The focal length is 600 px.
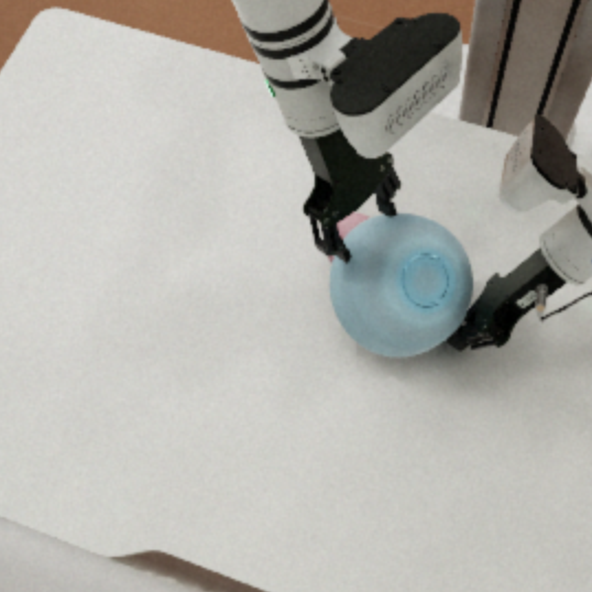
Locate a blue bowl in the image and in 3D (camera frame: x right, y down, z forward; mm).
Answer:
(399, 276), at (101, -15, 546)

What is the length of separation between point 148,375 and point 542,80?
2.383ft

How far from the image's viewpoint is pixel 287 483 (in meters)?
0.597

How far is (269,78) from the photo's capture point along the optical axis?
16.98 inches

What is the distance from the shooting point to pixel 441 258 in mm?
555

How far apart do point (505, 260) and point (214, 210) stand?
34.1cm

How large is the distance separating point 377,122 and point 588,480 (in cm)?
41.8

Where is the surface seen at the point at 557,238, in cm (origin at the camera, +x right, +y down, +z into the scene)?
(22.5, -4.7, 48.4)

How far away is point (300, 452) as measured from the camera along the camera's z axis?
607mm

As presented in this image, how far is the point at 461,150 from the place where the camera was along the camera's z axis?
0.716m

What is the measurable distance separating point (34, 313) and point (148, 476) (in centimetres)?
23.3

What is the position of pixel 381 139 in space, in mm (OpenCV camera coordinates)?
(57, -93, 375)

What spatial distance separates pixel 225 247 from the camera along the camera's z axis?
0.716m

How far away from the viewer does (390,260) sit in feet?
1.802

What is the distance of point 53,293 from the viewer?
0.728 meters
